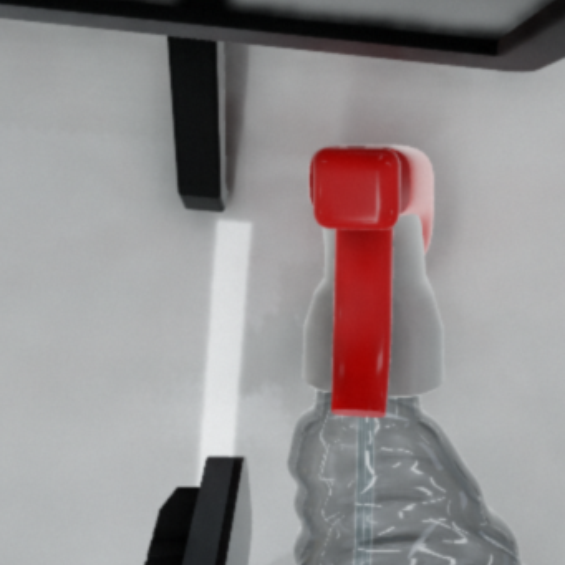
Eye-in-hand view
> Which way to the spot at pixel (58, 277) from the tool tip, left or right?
left
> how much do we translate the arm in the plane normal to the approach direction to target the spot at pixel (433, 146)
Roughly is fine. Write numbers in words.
one centimetre to the right, three centimetres up
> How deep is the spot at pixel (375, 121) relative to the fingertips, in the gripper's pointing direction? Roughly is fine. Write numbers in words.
eleven centimetres
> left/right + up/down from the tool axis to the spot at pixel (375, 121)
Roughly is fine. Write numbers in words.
zero centimetres to the left, three centimetres up
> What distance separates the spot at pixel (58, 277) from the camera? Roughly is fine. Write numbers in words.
twenty-two centimetres
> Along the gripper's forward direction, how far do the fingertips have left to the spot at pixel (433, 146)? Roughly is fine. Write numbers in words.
eleven centimetres
